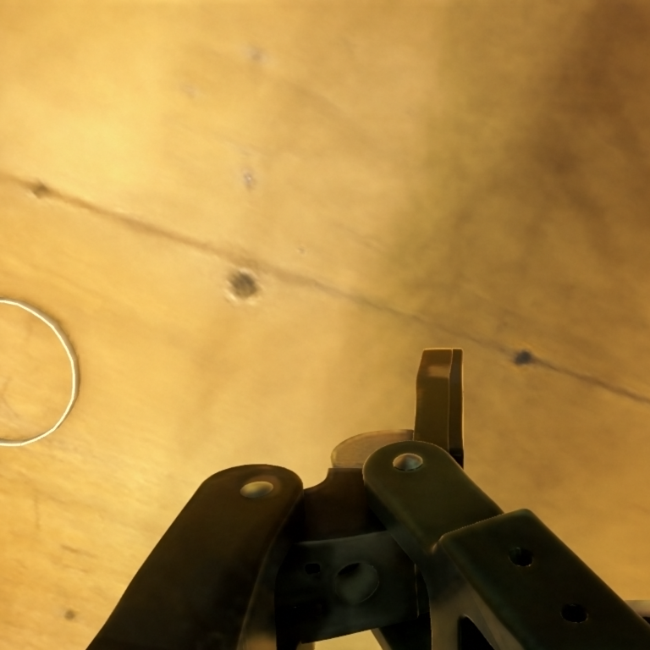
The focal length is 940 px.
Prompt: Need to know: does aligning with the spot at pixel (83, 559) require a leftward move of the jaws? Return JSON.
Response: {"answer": true}

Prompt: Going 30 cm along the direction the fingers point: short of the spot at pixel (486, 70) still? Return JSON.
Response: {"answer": false}

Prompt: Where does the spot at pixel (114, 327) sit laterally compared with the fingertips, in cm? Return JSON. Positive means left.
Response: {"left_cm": 13.7}

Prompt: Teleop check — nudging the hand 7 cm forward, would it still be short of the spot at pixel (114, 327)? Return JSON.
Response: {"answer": true}

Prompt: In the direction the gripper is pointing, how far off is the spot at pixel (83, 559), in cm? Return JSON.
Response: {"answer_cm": 10.9}

